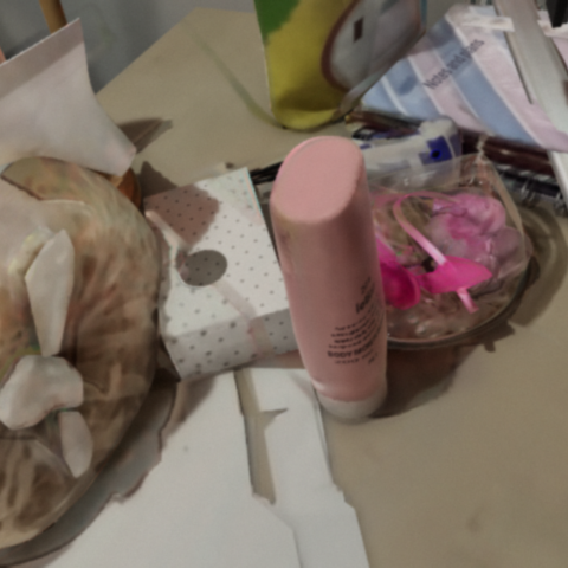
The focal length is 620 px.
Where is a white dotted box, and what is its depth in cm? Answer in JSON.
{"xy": [244, 315], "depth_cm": 36.2}
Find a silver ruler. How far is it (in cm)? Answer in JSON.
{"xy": [530, 40], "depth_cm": 45.8}
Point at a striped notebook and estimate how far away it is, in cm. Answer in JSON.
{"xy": [464, 55], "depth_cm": 47.1}
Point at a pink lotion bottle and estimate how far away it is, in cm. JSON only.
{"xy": [317, 173], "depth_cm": 24.5}
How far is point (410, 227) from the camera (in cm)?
34.0
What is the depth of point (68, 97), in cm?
39.4
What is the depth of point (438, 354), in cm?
36.2
